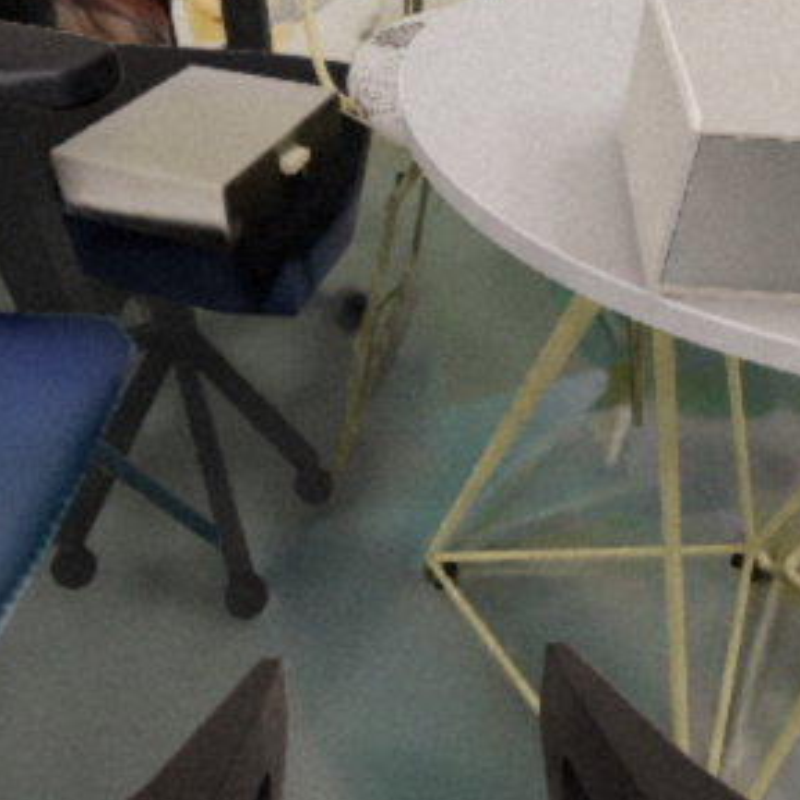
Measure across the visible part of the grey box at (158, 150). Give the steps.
Physical size ≈ 23.3 cm
Edge pixels: (72, 136), (312, 176)
Size in pixels = √((312 − 72)² + (176 − 136)²) = 243 px
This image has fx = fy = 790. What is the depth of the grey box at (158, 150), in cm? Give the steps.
Depth = focal length × physical size ÷ size in pixels = 790 × 23.3 ÷ 243 = 75.7 cm
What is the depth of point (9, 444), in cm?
60.7
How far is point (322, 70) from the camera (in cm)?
94.1
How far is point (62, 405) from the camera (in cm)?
63.6
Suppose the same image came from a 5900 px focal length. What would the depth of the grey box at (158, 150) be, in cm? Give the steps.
Depth = focal length × physical size ÷ size in pixels = 5900 × 23.3 ÷ 243 = 565.7 cm
